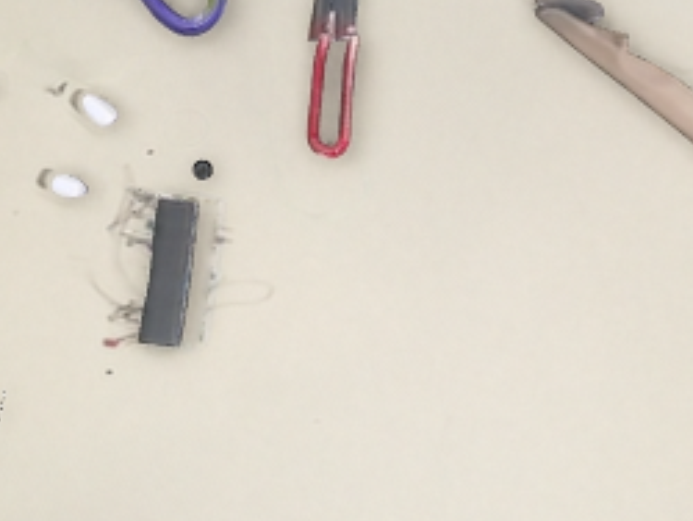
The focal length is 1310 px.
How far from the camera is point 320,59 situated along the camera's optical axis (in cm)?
67.6

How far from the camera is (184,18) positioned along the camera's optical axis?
26.58 inches

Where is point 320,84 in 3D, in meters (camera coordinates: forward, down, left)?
(0.676, -0.091, 0.013)

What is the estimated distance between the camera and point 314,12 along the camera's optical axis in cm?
68.0

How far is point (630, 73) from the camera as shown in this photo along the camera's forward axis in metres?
0.68

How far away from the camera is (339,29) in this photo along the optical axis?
0.68m

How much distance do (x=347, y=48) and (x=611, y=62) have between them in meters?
0.14

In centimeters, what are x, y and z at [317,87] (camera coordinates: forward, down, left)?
(67.6, -8.9, 1.5)

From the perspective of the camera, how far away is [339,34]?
678mm

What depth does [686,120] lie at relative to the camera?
678mm

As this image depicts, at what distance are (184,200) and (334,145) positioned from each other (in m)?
0.08

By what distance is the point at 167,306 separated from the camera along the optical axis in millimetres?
676
